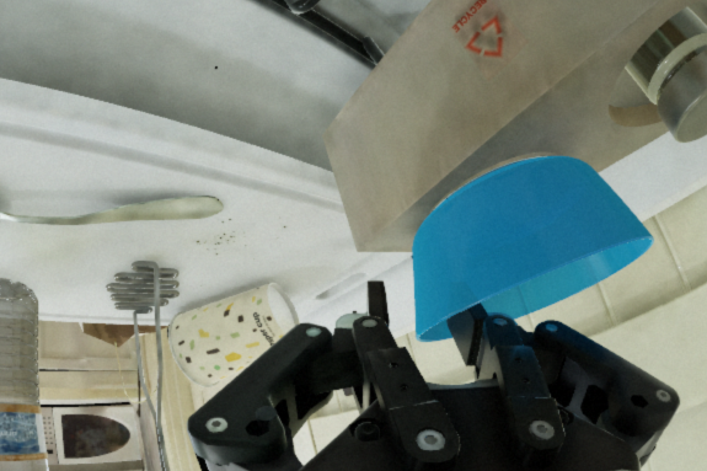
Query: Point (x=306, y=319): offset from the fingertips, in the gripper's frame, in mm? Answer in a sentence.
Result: Using the gripper's own axes, the move from the fingertips to point (x=306, y=319) is 92 millimeters to the left, 172 millimeters down and 299 millimeters forward.
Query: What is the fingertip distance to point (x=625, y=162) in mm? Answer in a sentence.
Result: From the fingertips, the distance to point (x=625, y=162) comes to 244 millimeters.
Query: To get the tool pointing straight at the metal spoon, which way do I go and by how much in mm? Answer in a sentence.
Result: To center the metal spoon on the tool axis, the gripper moves 133 millimeters to the left and 36 millimeters up.
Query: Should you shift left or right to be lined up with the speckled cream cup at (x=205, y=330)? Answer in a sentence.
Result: From the hand's current position, the speckled cream cup at (x=205, y=330) is to the left.
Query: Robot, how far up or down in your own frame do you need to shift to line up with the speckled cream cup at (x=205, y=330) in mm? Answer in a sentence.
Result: In the wrist view, the vertical jog that puts the tool tip in line with the speckled cream cup at (x=205, y=330) is 94 millimeters down.
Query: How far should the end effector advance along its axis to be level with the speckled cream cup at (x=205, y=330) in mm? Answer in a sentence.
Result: The remaining forward travel before the fingers are even with the speckled cream cup at (x=205, y=330) is 130 millimeters.
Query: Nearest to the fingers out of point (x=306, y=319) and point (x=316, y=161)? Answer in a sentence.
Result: Between point (x=306, y=319) and point (x=316, y=161), the end effector is closest to point (x=316, y=161).
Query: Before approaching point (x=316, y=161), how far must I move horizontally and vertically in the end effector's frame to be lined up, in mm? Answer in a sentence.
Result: To line the gripper up with point (x=316, y=161) in its own frame, it should move 56 millimeters to the left and 52 millimeters up.
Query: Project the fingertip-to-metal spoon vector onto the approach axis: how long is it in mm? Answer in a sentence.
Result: The gripper's remaining advance to be level with the metal spoon is 42 millimeters.
